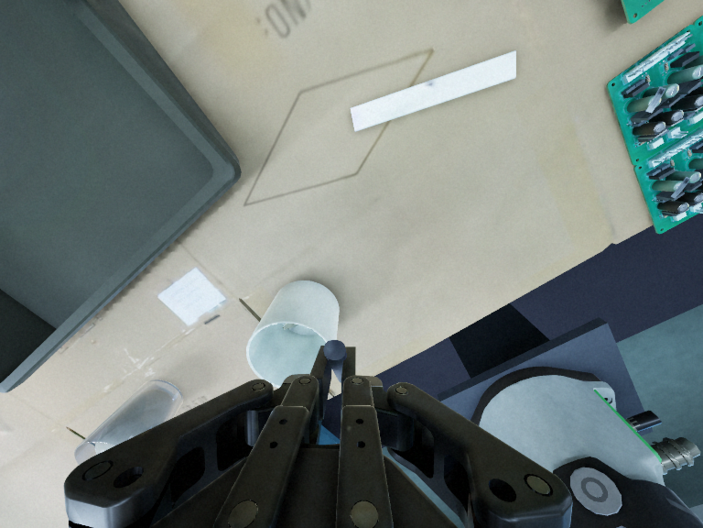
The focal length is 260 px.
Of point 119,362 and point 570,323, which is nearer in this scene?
point 119,362

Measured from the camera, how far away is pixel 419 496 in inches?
2.54

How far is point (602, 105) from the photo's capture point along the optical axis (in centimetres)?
23.8

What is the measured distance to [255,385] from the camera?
0.106 m

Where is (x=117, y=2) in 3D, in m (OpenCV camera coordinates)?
(-0.191, -0.213, 0.208)

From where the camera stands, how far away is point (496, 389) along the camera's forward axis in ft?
1.098

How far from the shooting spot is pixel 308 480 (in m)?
0.068

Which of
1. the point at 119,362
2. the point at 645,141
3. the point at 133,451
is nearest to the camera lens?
the point at 133,451

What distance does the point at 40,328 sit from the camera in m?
0.323

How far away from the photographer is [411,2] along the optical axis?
213mm

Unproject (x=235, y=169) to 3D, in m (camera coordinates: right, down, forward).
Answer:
(-0.089, -0.073, 0.196)

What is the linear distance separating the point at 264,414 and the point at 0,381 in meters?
0.393

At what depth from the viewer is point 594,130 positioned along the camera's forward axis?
246mm

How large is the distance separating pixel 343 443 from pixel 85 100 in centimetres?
35.9

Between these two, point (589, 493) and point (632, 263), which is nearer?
point (589, 493)

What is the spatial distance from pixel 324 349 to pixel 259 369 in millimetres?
160

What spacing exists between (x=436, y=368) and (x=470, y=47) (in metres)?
1.346
